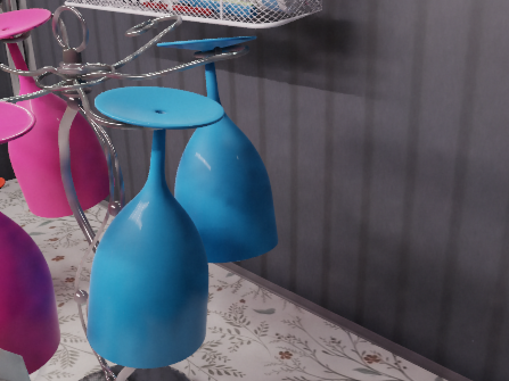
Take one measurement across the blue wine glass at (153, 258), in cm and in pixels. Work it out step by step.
Actual span ~ 18.1 cm
Edges: (150, 368), (160, 87)
Apparent span = sqrt((160 - 150)**2 + (368 - 87)**2) = 281 px
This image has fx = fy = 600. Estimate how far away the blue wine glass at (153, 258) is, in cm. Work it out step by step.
Distance = focal length * actual span / apparent span = 600 * 18.1 / 281 = 38.6 cm
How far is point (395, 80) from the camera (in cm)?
61.7
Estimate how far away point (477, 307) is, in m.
0.621
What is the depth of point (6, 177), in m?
1.236
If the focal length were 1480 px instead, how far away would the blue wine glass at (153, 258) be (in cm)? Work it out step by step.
Distance = focal length * actual span / apparent span = 1480 * 18.1 / 281 = 95.3 cm
